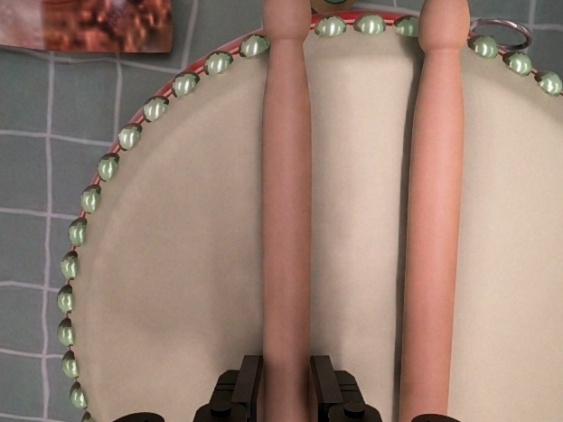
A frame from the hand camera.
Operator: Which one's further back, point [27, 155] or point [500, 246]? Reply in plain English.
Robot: I'd go with point [27, 155].
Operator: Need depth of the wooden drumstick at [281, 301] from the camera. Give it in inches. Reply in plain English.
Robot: About 5.4 in from the camera.
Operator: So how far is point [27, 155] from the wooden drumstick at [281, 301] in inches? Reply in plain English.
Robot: Around 8.6 in, point to point.
